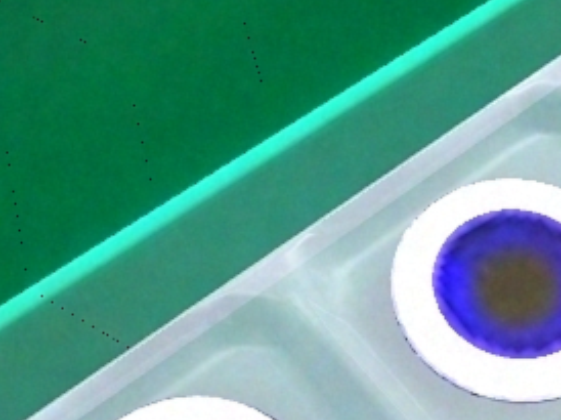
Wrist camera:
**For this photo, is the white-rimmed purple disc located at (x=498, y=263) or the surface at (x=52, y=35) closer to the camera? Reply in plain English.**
The nearer one is the white-rimmed purple disc located at (x=498, y=263).

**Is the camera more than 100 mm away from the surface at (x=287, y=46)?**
Yes.

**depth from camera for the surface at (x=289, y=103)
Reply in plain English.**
Maybe 233 mm.

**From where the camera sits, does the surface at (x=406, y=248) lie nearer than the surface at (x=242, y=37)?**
Yes.

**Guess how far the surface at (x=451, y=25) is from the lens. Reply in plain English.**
Approximately 240 mm.

